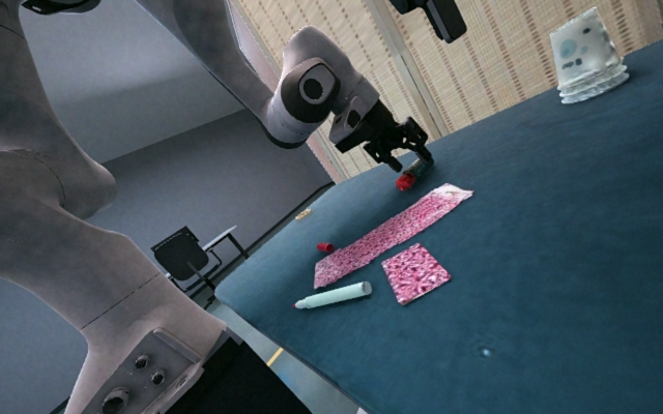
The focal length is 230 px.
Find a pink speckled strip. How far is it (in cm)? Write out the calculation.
Location: (396, 227)
Edge pixels: (385, 236), (421, 215)
Apparent size = sqrt((421 - 385)^2 + (236 - 215)^2) = 42 px
Actual size ≈ 6.5 cm
Depth = focal length * actual size / apparent size = 230 * 6.5 / 42 = 35.6 cm
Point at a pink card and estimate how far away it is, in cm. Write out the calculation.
Location: (413, 273)
Edge pixels: (390, 284), (436, 260)
Apparent size = sqrt((436 - 390)^2 + (284 - 260)^2) = 52 px
Actual size ≈ 5.6 cm
Depth = focal length * actual size / apparent size = 230 * 5.6 / 52 = 24.8 cm
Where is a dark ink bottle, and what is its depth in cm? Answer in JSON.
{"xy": [415, 168], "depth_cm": 50.0}
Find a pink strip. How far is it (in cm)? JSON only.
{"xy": [368, 245], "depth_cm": 38.4}
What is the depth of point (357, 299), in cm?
28.4
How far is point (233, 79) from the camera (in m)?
0.426
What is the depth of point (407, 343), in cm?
19.5
